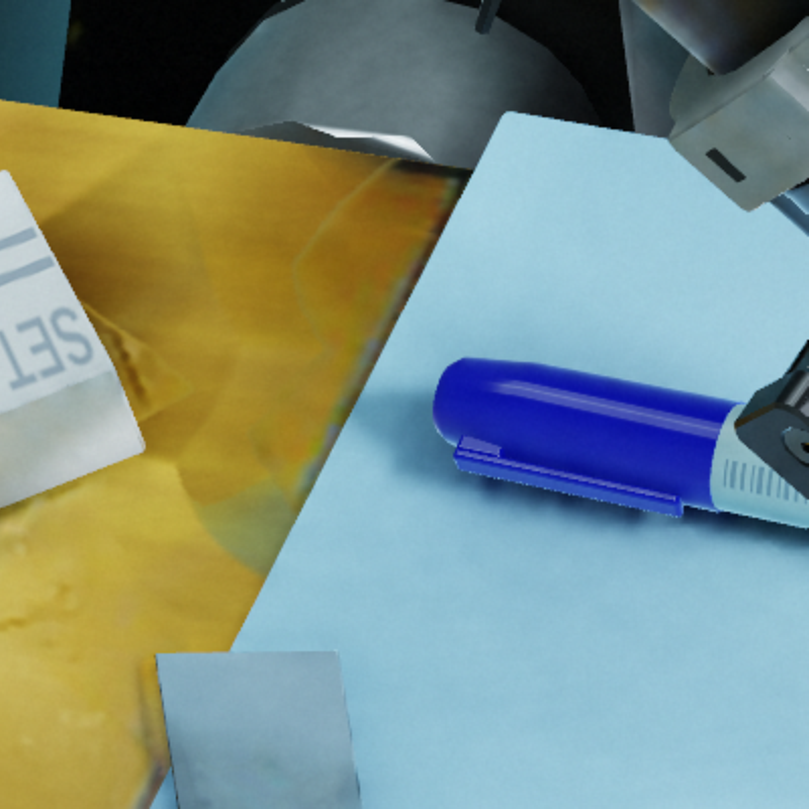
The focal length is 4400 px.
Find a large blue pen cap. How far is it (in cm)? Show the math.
Position in the image: (522, 443)
Opposite edges: (572, 493), (595, 372)
Apparent span = √((595 − 572)² + (493 − 372)²) = 123 px
True span ≈ 1.7 cm
Distance = focal length × true span / apparent span = 4400 × 1.7 / 123 = 60.8 cm
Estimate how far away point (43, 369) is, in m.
0.64
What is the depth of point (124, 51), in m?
1.15
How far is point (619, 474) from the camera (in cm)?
61.1
